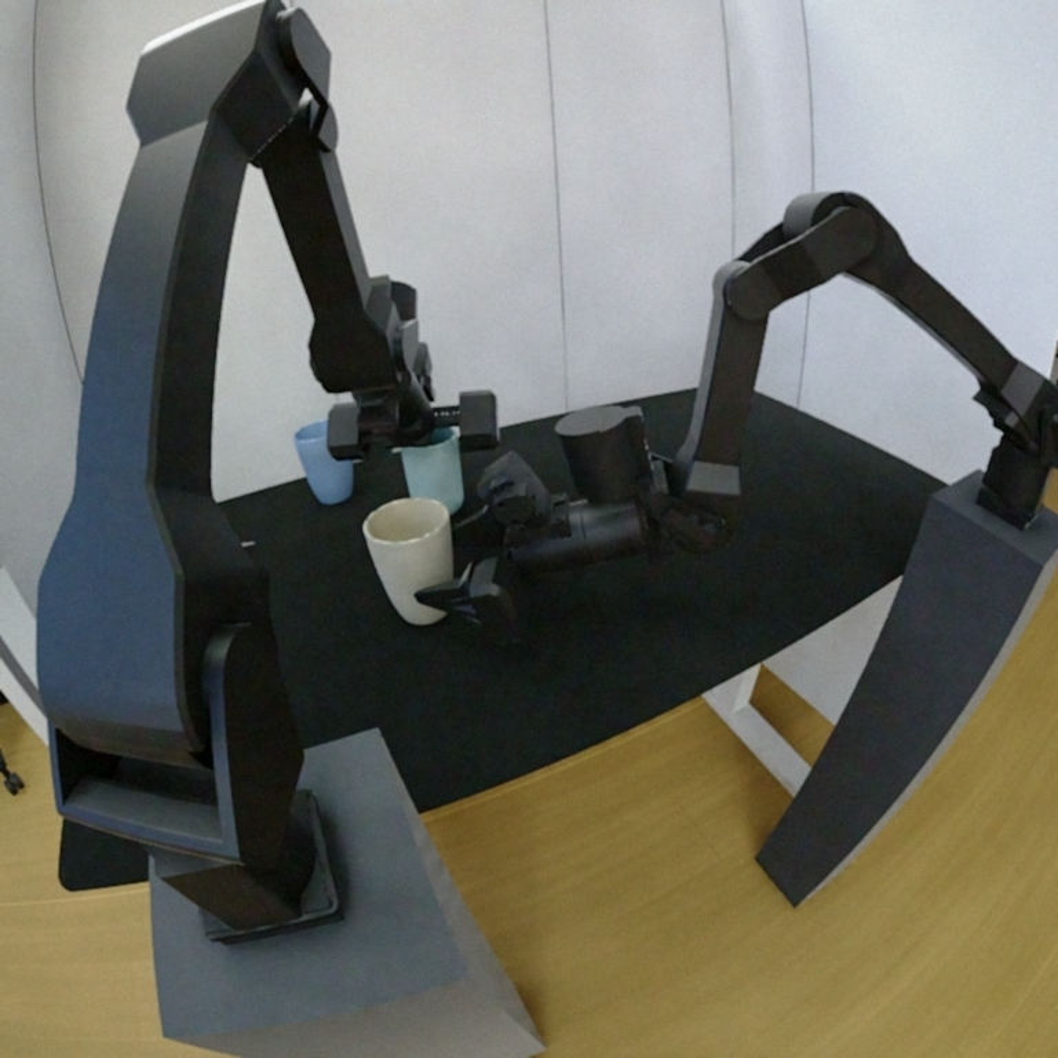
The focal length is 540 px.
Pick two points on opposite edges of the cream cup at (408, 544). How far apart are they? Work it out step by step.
Actual size ≈ 12.1 cm
Edge pixels: (403, 498), (417, 624)
Size in the image = √((417 - 403)² + (624 - 498)²) = 127 px
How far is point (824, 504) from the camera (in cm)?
65.3
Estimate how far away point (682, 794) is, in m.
1.028
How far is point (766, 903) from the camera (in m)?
0.787
